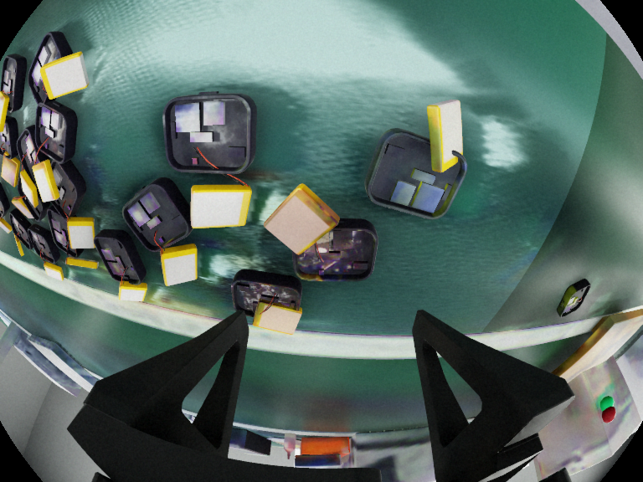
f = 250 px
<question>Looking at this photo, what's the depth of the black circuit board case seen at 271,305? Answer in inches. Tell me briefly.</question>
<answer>It's 7.0 inches away.</answer>
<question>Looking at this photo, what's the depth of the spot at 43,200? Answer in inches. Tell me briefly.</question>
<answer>It's 4.6 inches away.</answer>
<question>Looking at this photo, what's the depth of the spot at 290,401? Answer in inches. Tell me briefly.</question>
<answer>It's 13.4 inches away.</answer>
